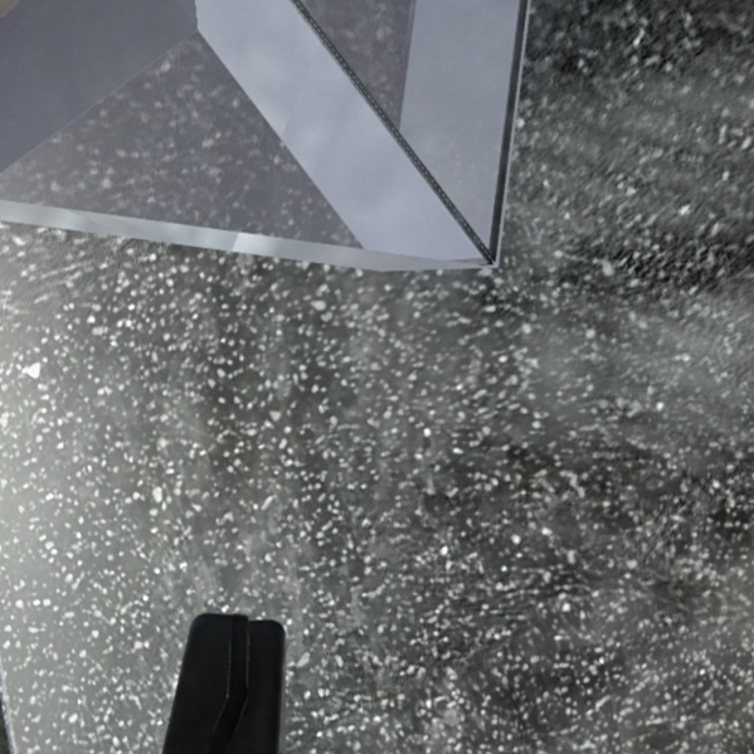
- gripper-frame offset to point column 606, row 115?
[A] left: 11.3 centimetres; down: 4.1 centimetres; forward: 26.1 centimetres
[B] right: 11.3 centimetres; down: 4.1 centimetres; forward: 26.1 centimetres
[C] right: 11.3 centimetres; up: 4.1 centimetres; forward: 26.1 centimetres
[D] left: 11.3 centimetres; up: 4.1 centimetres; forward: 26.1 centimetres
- [C]
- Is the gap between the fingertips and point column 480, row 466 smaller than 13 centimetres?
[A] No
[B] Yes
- [A]
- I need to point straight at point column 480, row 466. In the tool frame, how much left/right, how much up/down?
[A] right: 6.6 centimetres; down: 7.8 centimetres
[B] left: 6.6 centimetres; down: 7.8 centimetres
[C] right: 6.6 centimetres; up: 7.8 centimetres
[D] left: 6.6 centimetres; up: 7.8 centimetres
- [A]
